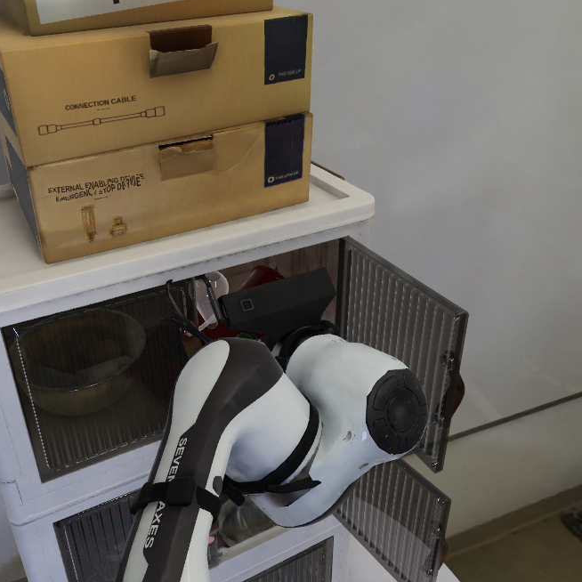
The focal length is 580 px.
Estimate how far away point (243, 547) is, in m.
0.844
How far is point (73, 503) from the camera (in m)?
0.660
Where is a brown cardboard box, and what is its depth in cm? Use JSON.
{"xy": [97, 215], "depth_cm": 58.7}
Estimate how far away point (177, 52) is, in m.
0.535
